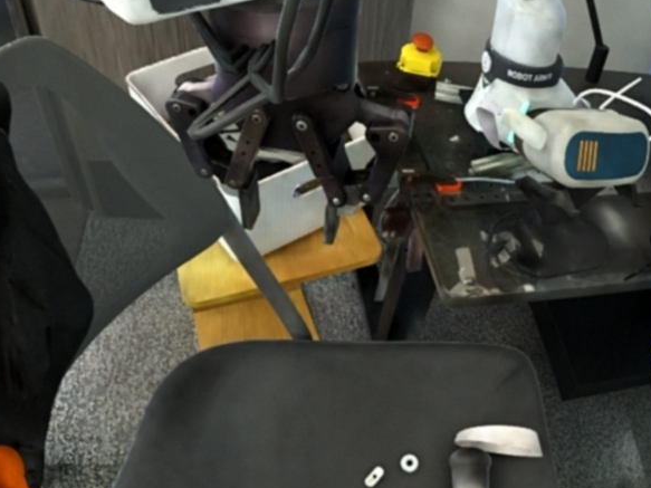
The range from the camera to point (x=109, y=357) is 142 cm.
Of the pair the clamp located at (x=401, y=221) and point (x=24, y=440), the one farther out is the clamp located at (x=401, y=221).
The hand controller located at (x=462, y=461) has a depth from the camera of 53 cm.
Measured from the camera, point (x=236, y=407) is 59 cm away.
